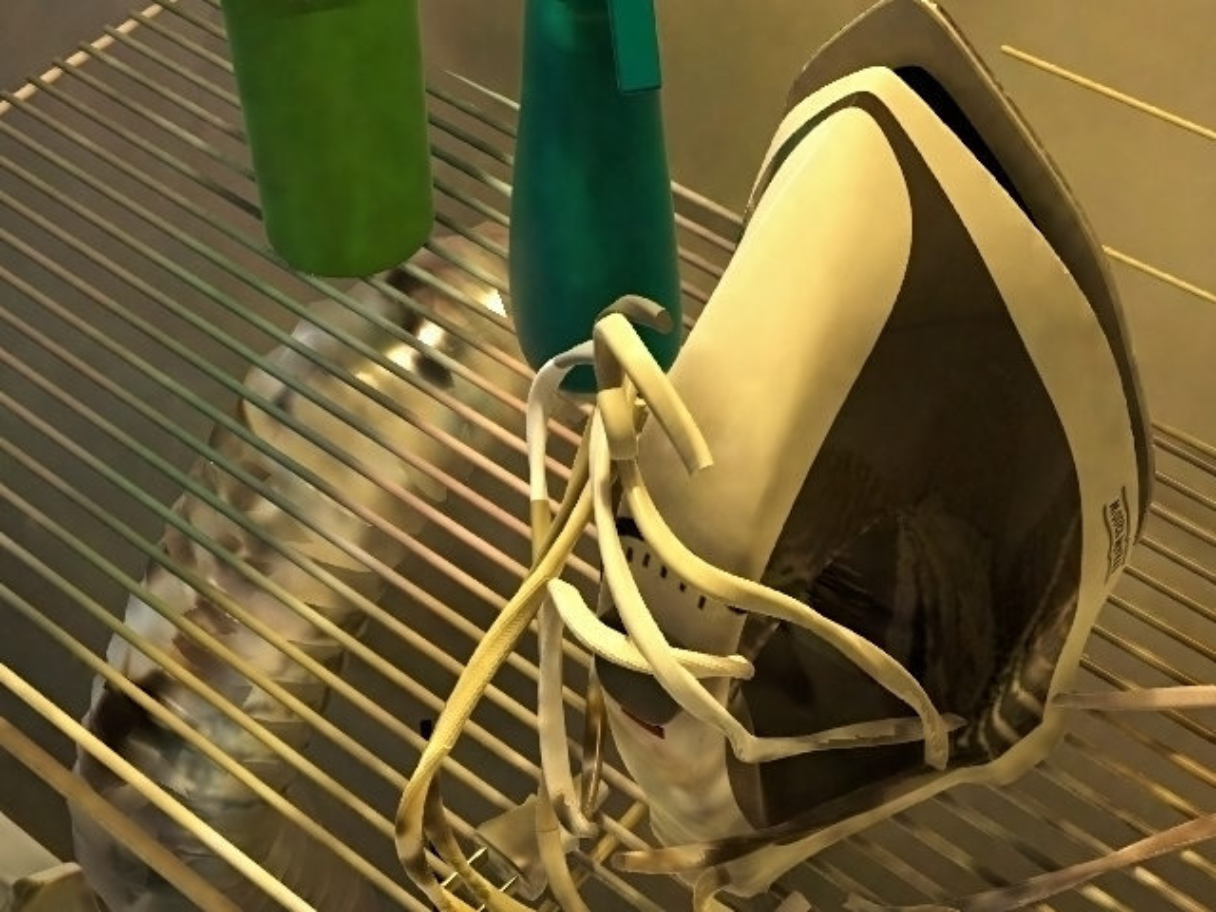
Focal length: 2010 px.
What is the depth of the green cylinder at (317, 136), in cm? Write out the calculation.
Real size ≈ 6.3 cm
Opposite edges: (247, 142), (429, 128)
Size in the image = √((429 - 247)² + (142 - 128)²) = 183 px
Depth = focal length × real size / size in the image = 2010 × 6.3 / 183 = 69.2 cm
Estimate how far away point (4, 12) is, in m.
0.997
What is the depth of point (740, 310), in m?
0.405
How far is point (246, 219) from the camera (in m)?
0.976
